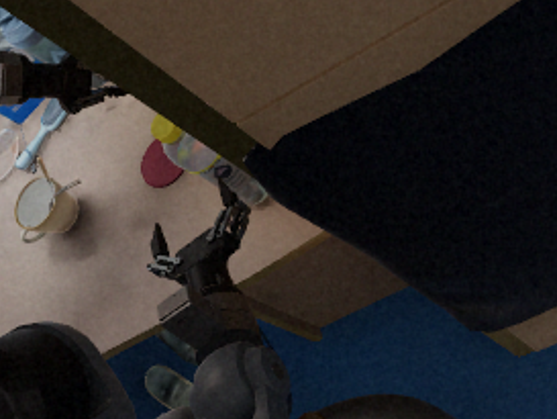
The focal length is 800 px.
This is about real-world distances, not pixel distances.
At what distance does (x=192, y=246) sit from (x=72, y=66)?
1.146 ft

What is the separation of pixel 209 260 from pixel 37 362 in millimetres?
369

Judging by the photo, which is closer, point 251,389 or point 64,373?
point 64,373

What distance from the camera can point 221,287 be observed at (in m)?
0.900

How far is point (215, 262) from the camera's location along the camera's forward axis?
94.1 cm

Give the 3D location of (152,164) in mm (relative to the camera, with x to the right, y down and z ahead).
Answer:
(-207, -74, 1303)

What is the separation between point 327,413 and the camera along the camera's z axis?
1543 millimetres

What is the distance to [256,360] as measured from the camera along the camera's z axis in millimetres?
817

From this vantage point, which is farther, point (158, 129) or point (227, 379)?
point (158, 129)

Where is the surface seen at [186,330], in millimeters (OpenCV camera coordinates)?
(-95, 123, 840)

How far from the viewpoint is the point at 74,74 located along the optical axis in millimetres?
1137

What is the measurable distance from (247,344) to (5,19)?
28.81 inches

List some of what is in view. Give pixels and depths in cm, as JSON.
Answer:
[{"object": "light blue hairbrush", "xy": [54, 115], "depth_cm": 143.3}, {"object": "cream cup", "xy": [64, 205], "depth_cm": 130.8}]

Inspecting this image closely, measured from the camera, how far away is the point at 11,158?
1483 millimetres

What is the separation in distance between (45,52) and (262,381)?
0.759 meters

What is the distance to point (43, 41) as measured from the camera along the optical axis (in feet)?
4.238

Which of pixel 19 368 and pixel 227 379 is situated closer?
pixel 19 368

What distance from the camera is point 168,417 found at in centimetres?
95.0
